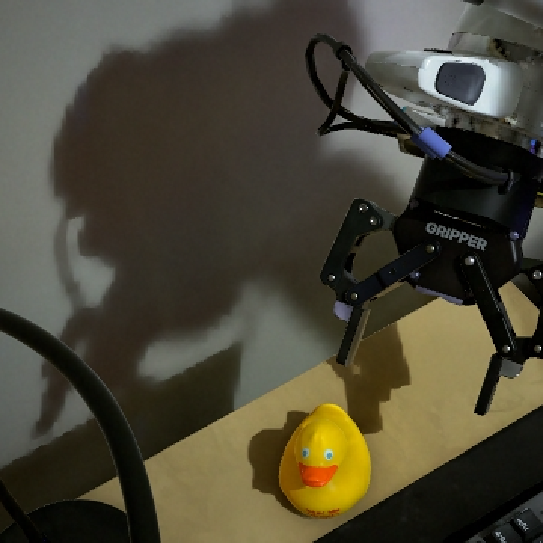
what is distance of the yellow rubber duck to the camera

approx. 0.686 metres

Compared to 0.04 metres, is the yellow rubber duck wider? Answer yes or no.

yes

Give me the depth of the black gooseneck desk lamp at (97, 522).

approx. 0.692 metres

